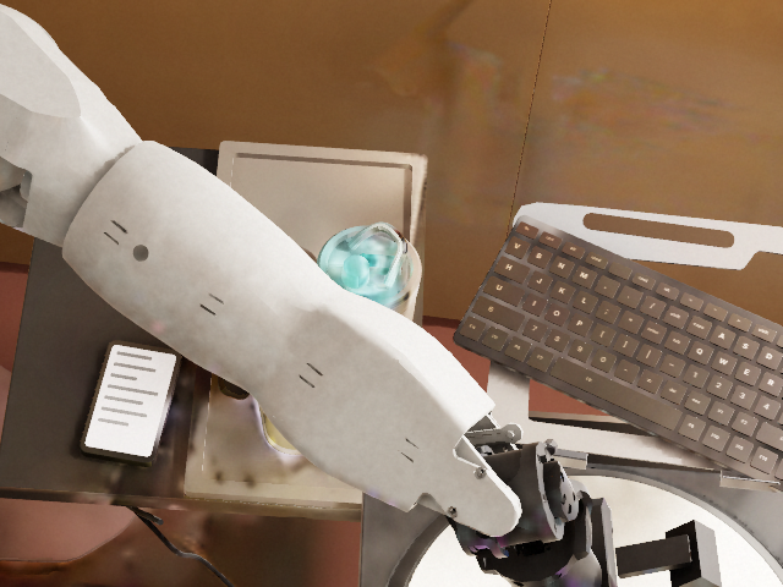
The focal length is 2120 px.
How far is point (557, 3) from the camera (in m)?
2.295
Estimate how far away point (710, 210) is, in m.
2.548
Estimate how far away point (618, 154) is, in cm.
248.6
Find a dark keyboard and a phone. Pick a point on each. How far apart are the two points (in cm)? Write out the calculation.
Dark keyboard: at (571, 284), depth ≈ 159.5 cm
Phone: at (137, 368), depth ≈ 205.7 cm
Difference in the image plane ≈ 37.4 cm
Depth difference = 205.7 - 159.5 = 46.2 cm
Distance = √(difference in the image plane² + depth difference²) = √(37.4² + 46.2²) = 59.4 cm
